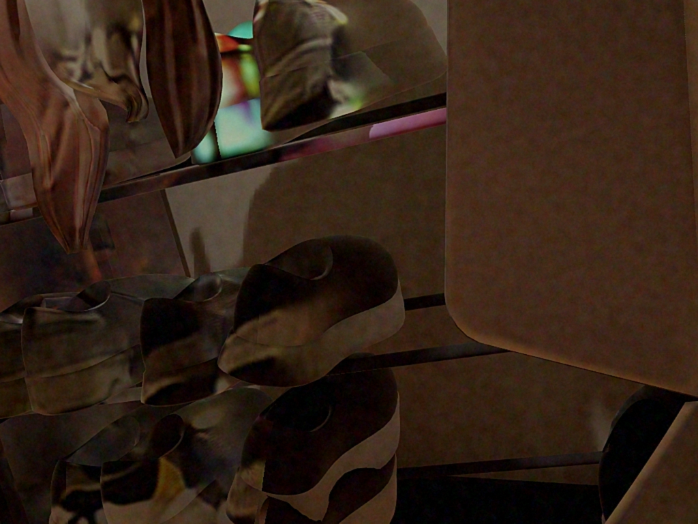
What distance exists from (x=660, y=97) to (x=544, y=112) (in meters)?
0.041

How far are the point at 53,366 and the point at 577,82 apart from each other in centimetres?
70.0

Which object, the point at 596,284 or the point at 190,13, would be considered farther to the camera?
the point at 190,13

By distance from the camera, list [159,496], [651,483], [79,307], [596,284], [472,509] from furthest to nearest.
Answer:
[472,509] → [79,307] → [159,496] → [596,284] → [651,483]

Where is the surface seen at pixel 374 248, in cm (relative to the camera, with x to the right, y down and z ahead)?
(2.2, -1.2, 102.5)

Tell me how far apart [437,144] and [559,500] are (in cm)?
43.5

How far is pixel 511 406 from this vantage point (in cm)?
138.8

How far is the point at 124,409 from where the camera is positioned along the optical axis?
1.578 m

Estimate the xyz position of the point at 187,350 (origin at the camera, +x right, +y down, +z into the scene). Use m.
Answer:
(-0.128, 0.070, 0.933)

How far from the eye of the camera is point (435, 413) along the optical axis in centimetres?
147.0

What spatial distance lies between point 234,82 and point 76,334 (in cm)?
25.4

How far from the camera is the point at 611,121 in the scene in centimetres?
39.2

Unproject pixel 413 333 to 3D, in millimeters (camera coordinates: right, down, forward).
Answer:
(79, 89, 1453)

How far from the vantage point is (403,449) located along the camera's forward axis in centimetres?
152.8

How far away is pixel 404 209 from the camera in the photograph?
140.0 cm

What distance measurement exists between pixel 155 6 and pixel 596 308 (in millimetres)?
563

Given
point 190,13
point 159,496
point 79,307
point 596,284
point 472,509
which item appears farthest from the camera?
point 472,509

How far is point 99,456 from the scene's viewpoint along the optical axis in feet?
3.643

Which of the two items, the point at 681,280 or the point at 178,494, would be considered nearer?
the point at 681,280

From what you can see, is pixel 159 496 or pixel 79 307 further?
pixel 79 307

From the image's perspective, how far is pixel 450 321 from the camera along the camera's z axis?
140.8 centimetres

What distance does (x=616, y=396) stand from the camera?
1.288 meters

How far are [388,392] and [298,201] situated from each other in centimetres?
48.2
